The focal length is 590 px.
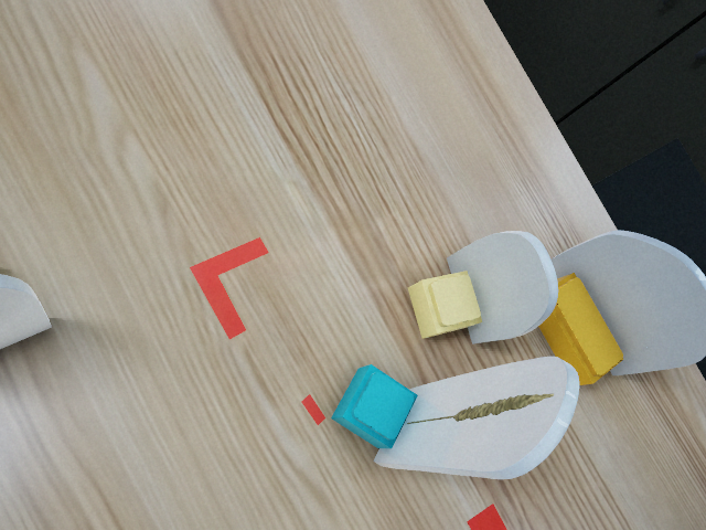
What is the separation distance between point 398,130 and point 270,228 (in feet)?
0.367

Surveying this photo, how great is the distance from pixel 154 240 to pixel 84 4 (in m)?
0.140

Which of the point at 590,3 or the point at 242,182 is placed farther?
the point at 590,3

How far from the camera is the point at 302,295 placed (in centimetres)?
33.0

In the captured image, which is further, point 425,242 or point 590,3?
point 590,3

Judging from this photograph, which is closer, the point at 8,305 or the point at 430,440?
the point at 8,305

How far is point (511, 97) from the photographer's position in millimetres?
424

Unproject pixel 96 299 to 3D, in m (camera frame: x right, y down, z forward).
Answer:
(-0.125, 0.017, 0.293)

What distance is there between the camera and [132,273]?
302 millimetres

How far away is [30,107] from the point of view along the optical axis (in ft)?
1.007

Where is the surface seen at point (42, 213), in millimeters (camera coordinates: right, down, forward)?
(-153, -25, 295)

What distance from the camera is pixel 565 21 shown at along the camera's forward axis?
42.46 inches

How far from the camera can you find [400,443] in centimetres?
29.6

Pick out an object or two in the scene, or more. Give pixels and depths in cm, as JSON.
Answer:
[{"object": "tall white card", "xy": [487, 406], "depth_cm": 23.5}]

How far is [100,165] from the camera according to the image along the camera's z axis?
31.1 centimetres

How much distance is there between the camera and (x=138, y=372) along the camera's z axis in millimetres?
291

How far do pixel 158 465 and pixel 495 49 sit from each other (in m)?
0.355

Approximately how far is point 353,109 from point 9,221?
0.661ft
